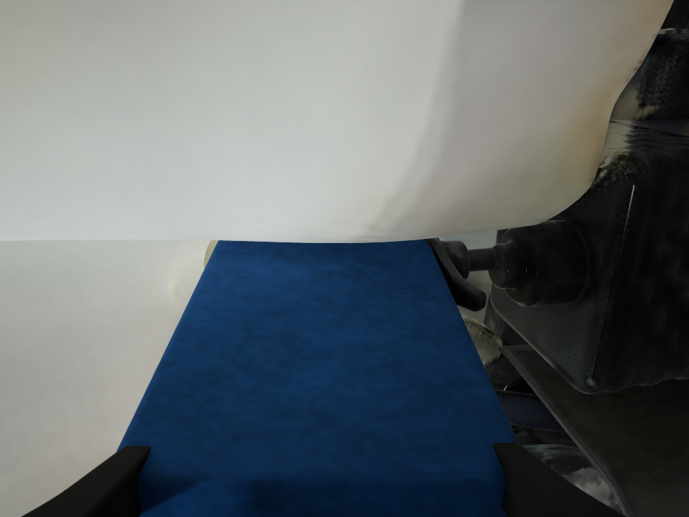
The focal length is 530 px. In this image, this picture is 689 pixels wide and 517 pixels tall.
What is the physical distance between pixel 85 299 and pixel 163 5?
17.6cm

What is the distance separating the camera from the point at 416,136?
0.430 ft

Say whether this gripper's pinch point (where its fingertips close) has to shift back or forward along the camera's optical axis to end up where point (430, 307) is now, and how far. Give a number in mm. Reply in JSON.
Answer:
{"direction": "forward", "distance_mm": 27}

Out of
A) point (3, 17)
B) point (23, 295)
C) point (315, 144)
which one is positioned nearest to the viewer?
point (3, 17)

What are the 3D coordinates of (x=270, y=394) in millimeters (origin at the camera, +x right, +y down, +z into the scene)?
(-15, 27, 107)

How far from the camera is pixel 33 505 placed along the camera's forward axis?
27.1 centimetres

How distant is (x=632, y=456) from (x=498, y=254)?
0.10 m

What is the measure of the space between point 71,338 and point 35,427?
2.04 inches

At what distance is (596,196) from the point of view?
0.557 ft

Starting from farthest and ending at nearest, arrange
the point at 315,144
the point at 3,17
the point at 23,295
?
1. the point at 23,295
2. the point at 315,144
3. the point at 3,17

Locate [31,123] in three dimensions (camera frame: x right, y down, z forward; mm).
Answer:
(-69, -30, 117)

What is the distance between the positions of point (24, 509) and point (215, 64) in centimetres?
26.6

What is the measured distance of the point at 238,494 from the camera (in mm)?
89

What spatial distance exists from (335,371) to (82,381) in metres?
0.20

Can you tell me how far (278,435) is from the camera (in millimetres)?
97

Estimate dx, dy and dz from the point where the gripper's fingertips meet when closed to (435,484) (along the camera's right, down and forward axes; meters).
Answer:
(0.020, -0.001, -0.024)

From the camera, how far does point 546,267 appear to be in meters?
0.17

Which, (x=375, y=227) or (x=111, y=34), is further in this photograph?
(x=375, y=227)

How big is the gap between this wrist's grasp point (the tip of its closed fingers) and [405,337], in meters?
0.03

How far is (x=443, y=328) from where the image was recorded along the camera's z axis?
0.430ft

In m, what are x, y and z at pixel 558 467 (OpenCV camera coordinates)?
(0.103, 0.101, 0.258)

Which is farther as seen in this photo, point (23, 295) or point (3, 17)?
point (23, 295)

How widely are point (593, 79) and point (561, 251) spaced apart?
61mm

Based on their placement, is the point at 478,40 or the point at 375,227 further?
the point at 375,227

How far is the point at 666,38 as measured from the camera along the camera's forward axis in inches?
8.43

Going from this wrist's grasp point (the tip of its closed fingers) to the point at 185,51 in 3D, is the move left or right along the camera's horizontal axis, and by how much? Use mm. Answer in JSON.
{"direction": "left", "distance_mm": 29}

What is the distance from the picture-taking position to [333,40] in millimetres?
114
